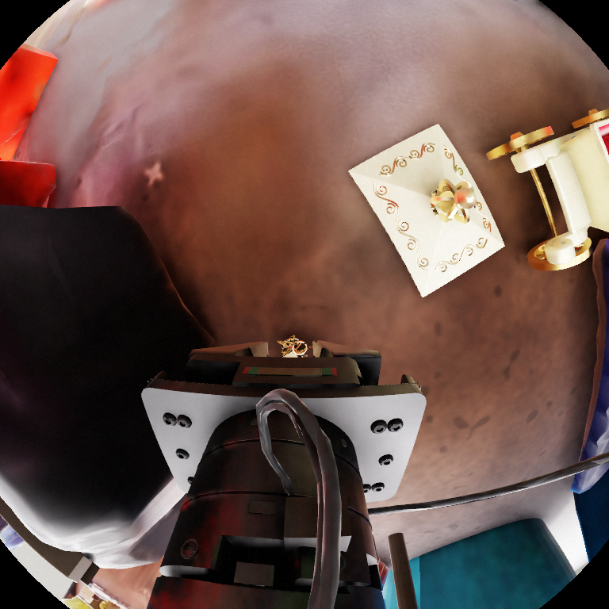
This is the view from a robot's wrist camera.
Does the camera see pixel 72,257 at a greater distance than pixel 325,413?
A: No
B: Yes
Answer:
B
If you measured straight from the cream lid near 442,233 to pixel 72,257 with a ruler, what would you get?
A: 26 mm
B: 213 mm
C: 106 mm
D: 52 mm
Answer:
B
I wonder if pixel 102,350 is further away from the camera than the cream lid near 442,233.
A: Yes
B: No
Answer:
B
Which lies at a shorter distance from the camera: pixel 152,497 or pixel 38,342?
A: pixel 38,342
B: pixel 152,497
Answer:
A
